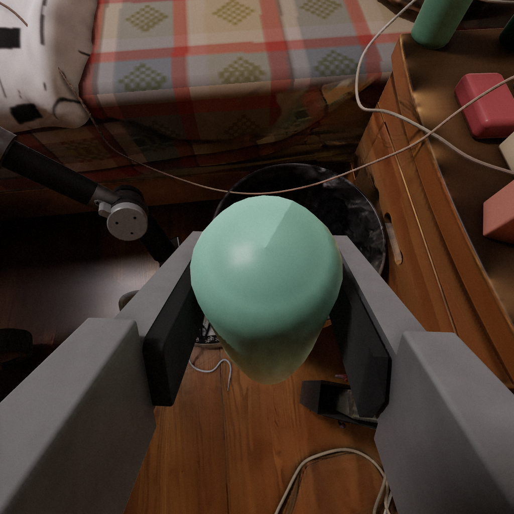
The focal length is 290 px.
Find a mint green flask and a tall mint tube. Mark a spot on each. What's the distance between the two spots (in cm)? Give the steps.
Mint green flask: at (430, 19), depth ≈ 35.8 cm
Tall mint tube: at (274, 298), depth ≈ 4.1 cm
Offset across the image ≈ 36.1 cm
Depth offset = 35.8 - 4.1 = 31.7 cm
Distance = √(offset across the image² + depth offset²) = √(36.1² + 31.7²) = 48.0 cm
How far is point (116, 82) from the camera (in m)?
0.444
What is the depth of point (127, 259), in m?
0.774
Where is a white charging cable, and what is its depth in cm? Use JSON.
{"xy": [384, 28], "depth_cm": 43.0}
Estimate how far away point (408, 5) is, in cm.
42.2
